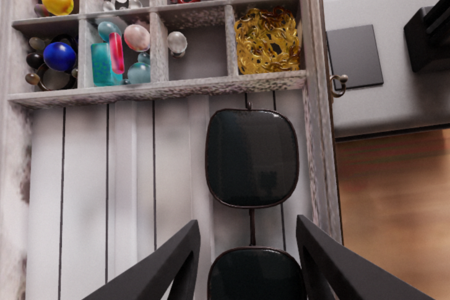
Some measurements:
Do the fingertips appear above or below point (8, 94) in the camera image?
below

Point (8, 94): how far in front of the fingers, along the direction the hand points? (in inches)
2.4

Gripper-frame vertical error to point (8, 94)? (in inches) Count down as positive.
-2.2

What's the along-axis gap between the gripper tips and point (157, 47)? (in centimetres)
6.7

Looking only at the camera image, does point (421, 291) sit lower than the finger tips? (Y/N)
Y

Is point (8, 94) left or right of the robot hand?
left

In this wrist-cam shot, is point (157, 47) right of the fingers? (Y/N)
N

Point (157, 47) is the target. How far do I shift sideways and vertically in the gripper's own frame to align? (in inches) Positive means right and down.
(-2.1, -3.2)

